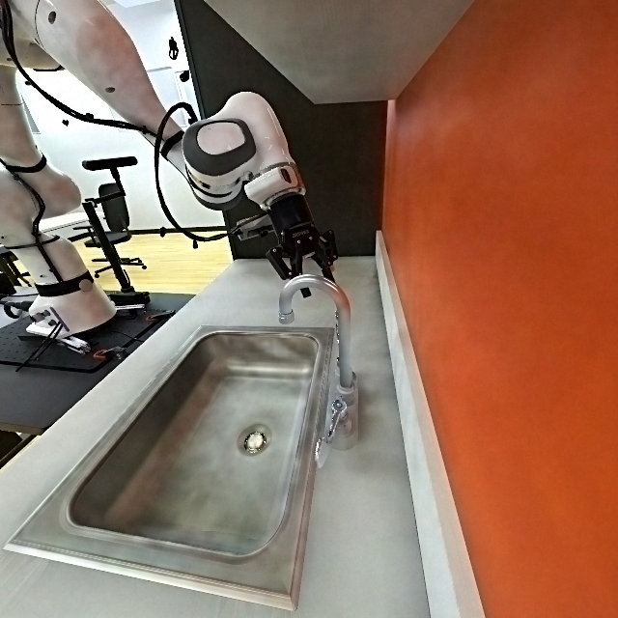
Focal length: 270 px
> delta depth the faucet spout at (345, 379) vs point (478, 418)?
Approximately 220 millimeters.
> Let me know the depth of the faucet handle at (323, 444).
Approximately 299 millimeters.
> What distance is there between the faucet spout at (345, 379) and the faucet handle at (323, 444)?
Approximately 129 millimeters.
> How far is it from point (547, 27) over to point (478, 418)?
Approximately 224 millimeters.
